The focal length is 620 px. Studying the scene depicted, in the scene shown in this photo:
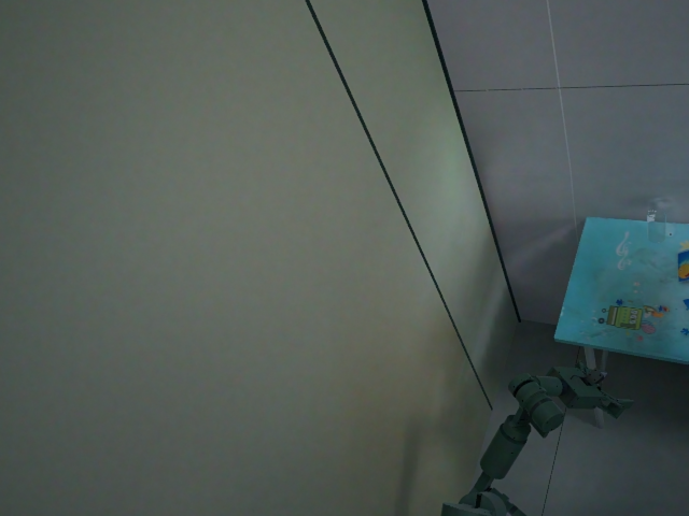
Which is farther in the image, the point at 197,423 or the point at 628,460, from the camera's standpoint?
the point at 628,460

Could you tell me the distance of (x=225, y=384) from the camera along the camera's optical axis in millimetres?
1058

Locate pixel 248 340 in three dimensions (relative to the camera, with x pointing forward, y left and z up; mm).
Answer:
(1099, 172, -147)

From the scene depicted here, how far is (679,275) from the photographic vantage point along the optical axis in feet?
5.677

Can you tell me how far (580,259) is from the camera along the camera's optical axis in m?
1.884

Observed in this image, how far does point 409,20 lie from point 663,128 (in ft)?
2.333

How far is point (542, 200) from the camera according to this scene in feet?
6.546

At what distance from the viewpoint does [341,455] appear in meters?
1.438

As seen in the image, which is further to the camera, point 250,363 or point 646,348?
point 646,348

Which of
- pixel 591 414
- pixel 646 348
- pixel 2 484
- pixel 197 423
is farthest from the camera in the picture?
pixel 591 414

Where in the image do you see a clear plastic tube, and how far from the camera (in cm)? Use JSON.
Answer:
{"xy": [656, 215], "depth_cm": 179.3}

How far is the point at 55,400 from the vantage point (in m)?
0.780

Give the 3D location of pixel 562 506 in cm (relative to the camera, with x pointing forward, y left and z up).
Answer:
(217.3, -76.8, -87.8)

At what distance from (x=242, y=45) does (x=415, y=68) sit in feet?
2.187

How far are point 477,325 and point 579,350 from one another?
0.571 m

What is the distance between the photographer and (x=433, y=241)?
1.780 metres

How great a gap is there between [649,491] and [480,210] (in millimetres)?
1120

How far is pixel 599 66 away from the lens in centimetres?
151.3
